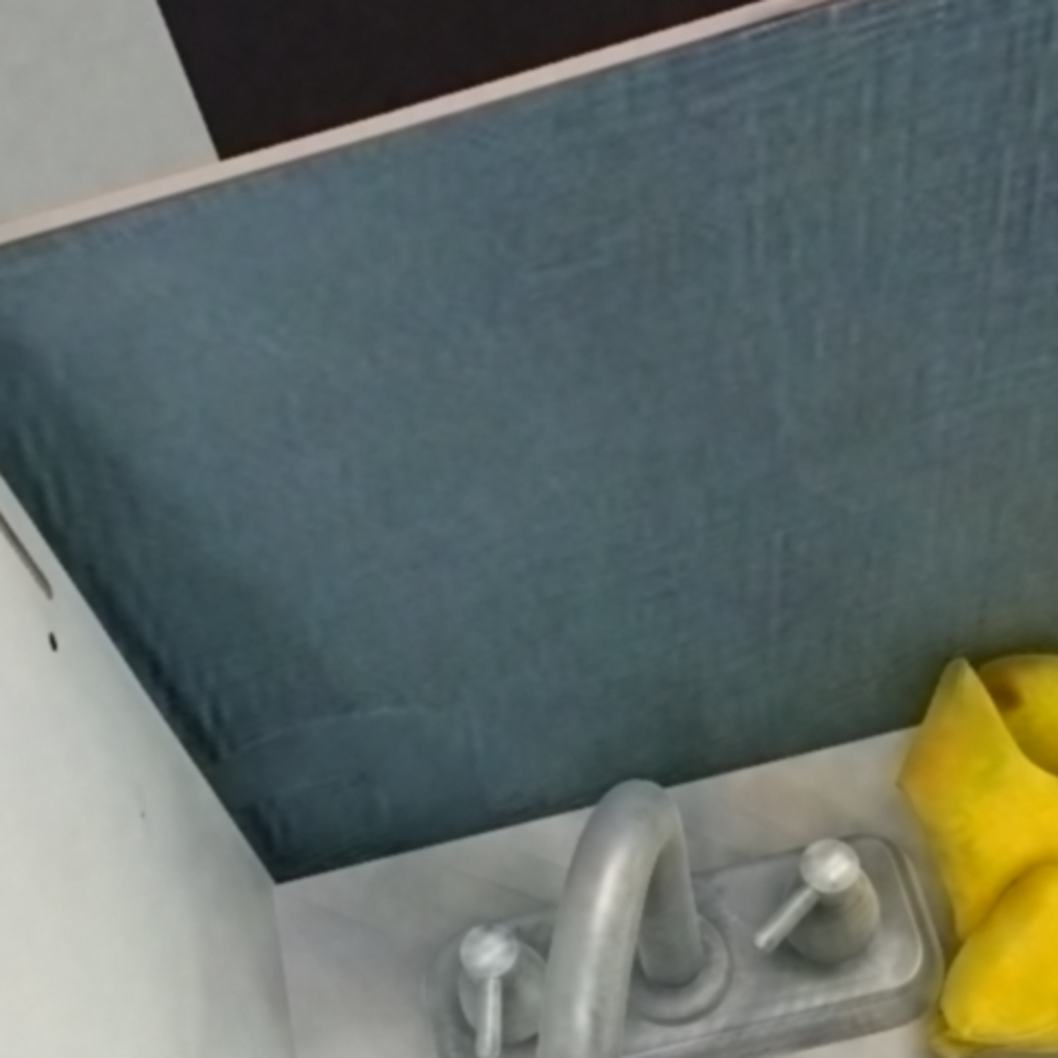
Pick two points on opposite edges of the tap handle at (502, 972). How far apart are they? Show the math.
Actual span ≈ 3.7 cm
Edge pixels: (497, 1055), (505, 927)
Span in pixels = √((505 − 497)² + (1055 − 927)²) = 128 px
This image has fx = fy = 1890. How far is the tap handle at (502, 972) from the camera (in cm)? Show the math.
Distance from the camera = focal length × actual span ÷ span in pixels = 1890 × 3.7 ÷ 128 = 54.6 cm
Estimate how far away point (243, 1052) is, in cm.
52.1
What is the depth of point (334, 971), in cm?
60.5
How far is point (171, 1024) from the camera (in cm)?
45.3
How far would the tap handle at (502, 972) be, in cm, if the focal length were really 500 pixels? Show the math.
Distance from the camera = focal length × actual span ÷ span in pixels = 500 × 3.7 ÷ 128 = 14.5 cm
